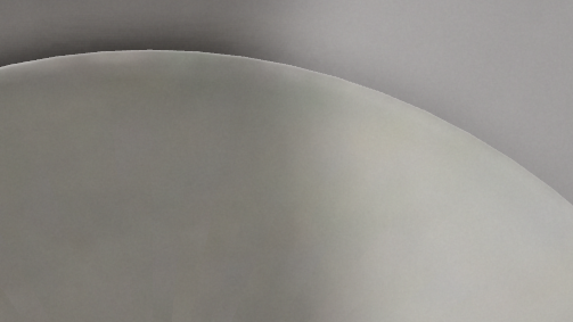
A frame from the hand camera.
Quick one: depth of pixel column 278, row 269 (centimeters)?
7.2 cm.
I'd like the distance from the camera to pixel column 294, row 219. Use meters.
0.074 m.
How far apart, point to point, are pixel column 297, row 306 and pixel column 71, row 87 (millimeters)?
21 mm.
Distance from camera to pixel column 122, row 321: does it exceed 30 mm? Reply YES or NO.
YES.
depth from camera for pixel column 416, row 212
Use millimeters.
75 mm.
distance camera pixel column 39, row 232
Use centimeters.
7.2 cm.
